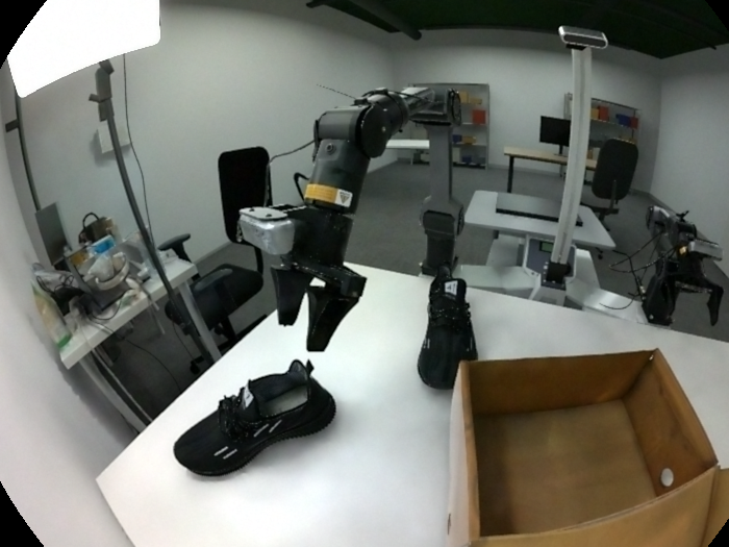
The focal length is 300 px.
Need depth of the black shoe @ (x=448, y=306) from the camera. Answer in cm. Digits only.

48.6

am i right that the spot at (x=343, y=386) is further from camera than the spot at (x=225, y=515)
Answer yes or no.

Yes.

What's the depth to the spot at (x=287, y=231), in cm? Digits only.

22.3

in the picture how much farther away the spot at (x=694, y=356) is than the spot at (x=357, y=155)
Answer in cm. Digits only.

6.3

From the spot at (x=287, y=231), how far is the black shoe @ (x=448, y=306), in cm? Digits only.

34.3

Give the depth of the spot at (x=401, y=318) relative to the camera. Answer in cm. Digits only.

60.5

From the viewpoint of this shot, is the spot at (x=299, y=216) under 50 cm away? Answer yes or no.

Yes.

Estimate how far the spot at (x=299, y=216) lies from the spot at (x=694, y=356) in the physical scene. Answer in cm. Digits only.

83.4

